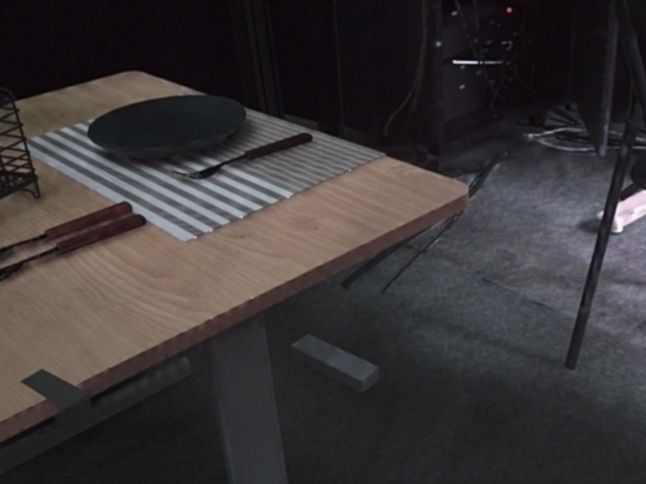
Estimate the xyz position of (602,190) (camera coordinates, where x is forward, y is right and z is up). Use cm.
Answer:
(225.9, 77.3, 14.3)

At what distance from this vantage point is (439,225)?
2.159 meters

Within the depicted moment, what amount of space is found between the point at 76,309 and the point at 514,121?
1.946m

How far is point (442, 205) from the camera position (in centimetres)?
89.5

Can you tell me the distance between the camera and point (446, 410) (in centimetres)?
151.1

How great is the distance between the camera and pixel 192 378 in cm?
166.9

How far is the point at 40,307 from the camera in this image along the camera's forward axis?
30.45 inches

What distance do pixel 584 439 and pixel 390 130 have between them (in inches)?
48.99

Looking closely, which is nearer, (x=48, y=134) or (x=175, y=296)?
(x=175, y=296)

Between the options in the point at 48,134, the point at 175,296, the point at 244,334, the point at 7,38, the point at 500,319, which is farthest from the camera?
the point at 7,38

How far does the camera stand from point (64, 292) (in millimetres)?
795

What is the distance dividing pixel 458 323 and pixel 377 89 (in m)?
0.909

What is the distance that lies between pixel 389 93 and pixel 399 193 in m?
1.495

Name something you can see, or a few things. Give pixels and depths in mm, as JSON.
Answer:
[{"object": "round plate", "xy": [167, 118], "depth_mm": 1195}, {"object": "black wire utensil holder", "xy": [13, 173], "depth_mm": 999}, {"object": "fork", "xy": [293, 140], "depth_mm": 1071}]

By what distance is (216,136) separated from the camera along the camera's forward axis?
1.057 meters

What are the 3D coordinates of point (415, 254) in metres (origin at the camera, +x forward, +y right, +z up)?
(2.036, 0.228, -0.030)

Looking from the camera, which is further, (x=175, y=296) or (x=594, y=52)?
(x=594, y=52)

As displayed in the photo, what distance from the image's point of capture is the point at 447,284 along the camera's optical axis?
74.71 inches
